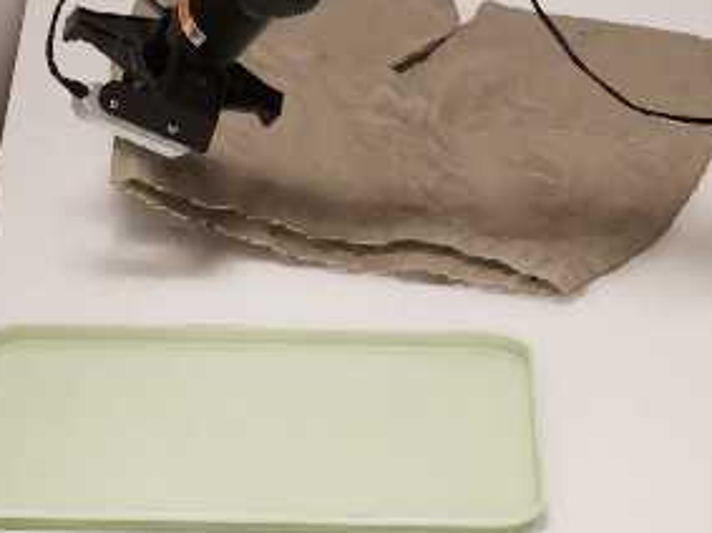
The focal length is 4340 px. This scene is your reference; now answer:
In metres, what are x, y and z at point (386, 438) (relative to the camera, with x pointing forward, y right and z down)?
(2.862, 0.020, 0.114)

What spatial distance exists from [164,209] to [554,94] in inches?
16.18

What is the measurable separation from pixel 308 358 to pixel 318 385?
40mm

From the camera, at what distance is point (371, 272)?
3078 millimetres

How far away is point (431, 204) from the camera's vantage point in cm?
317.1

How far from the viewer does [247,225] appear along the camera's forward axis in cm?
310.3

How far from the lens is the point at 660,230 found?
3.151m

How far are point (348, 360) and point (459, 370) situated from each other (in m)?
0.076

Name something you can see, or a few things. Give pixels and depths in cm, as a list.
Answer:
- green tray (149, 436): 285.8 cm

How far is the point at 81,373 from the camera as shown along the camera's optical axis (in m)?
2.935

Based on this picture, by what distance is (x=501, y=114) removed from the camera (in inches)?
130.98

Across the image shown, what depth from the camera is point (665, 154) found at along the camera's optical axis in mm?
3248

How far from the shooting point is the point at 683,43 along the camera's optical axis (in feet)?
11.315

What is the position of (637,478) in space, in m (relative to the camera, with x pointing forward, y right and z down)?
(2.828, 0.184, 0.139)
